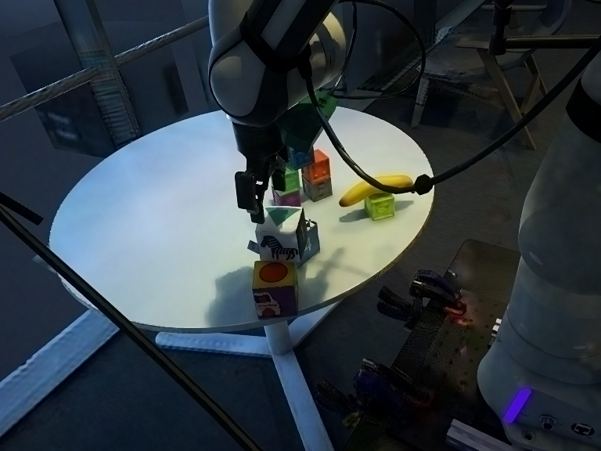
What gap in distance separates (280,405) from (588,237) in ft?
4.475

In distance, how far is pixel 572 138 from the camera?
14.71 inches

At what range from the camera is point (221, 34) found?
571 mm

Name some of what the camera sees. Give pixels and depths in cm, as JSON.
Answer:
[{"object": "red-orange cube", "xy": [309, 173], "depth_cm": 111.9}, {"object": "patterned toy cube", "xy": [283, 243], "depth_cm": 84.2}, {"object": "multicoloured toy cube", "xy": [279, 286], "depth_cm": 83.3}]

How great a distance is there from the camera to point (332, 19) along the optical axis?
542 mm

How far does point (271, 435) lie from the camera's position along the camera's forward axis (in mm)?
1469

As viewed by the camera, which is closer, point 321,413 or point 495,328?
point 495,328

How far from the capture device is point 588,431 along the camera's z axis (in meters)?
0.556

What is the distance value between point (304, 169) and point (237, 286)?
0.343 m

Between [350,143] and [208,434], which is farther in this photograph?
[208,434]

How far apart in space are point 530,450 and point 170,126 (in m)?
1.394

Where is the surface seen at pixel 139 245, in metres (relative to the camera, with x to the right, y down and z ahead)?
(-0.376, 0.047, 1.099)

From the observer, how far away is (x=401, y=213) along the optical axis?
3.556 ft

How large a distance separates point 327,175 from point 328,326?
32.35 inches

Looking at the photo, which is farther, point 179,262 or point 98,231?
point 98,231

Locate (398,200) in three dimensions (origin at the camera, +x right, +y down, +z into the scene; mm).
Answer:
(235, -61, 1125)

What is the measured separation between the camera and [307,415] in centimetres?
148.2

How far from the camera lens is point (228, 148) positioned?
1428 mm
